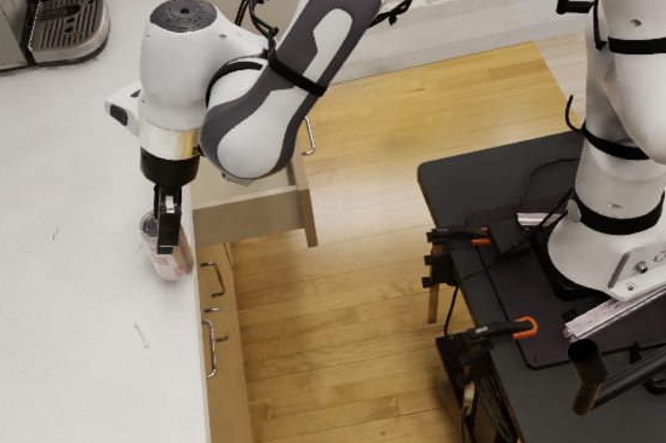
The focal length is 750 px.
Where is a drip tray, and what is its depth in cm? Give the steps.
Location: (86, 29)
Edges: (30, 36), (111, 23)
Span in the image = sqrt((111 - 30)^2 + (36 - 23)^2) = 82 px
True span: about 15.6 cm
Distance = focal length * true span / span in the image = 750 * 15.6 / 82 = 142.7 cm
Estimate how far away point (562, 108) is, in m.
2.45
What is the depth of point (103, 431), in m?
0.97
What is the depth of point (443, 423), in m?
1.84
